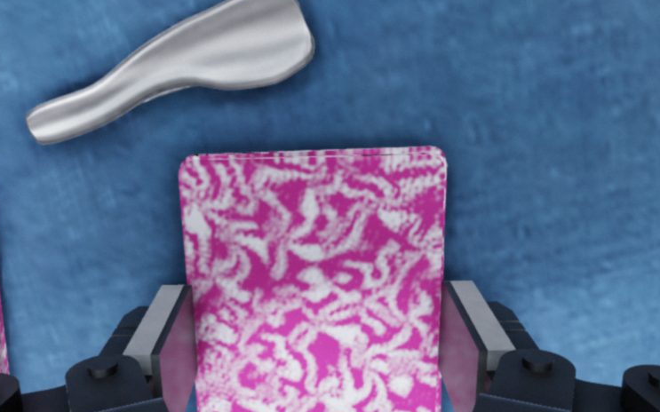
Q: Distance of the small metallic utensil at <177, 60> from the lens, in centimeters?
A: about 13.9 centimeters
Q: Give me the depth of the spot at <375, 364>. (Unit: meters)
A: about 0.158 meters
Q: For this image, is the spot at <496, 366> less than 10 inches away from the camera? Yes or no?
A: yes
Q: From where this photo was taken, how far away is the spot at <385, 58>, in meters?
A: about 0.146 meters
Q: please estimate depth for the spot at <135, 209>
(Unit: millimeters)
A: about 154 millimeters
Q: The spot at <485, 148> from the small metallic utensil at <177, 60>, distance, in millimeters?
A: about 69 millimeters
